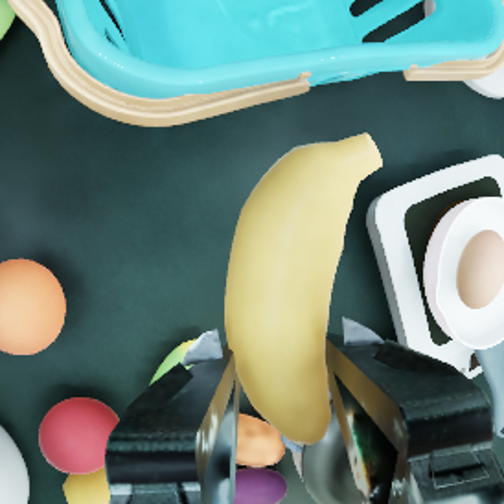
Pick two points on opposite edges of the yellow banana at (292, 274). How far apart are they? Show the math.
Real span ≈ 8.2 cm
Opposite edges: (264, 417), (319, 143)
Span in pixels = √((319 − 264)² + (417 − 143)²) = 279 px
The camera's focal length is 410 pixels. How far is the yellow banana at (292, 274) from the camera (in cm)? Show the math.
Depth = focal length × real span / span in pixels = 410 × 8.2 / 279 = 12.1 cm
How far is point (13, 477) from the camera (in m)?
0.23
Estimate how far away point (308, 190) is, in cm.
10.7
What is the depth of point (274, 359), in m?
0.12
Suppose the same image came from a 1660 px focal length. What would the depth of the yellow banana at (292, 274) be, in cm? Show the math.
Depth = focal length × real span / span in pixels = 1660 × 8.2 / 279 = 48.8 cm
